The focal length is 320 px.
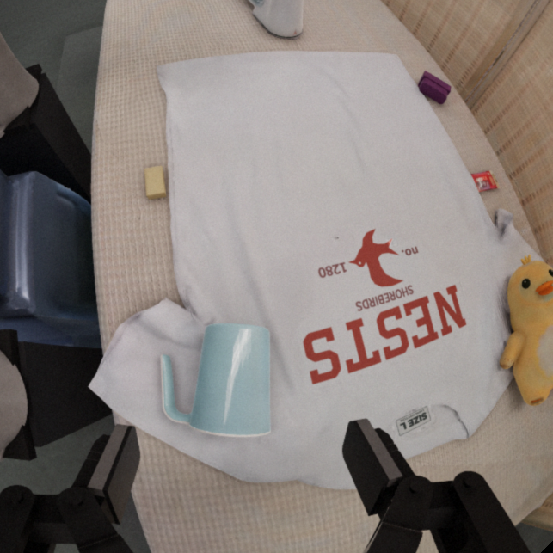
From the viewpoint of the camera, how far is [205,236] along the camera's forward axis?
14.75 inches

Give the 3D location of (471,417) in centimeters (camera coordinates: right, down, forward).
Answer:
(27.8, 20.9, 37.2)

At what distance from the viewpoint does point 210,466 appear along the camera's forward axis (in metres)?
0.32

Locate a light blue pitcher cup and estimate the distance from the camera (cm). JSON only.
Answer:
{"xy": [231, 374], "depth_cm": 27.8}

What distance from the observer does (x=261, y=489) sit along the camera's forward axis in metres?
0.32

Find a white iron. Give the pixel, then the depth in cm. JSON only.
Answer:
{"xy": [273, 6], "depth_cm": 43.3}

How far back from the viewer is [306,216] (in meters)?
0.40

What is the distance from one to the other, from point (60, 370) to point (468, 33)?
106.2 centimetres

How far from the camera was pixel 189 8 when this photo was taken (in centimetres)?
48.5

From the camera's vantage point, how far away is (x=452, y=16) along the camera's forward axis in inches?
20.14

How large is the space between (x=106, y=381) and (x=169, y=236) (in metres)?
0.19

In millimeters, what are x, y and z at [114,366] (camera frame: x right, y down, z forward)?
(-176, 110, 321)

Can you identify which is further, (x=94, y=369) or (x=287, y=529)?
(x=94, y=369)

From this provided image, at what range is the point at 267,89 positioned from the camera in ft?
1.46

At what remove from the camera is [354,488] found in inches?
13.09

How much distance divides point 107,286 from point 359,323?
0.30m

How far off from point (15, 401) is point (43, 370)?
0.08 metres

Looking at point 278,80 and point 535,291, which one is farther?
point 278,80
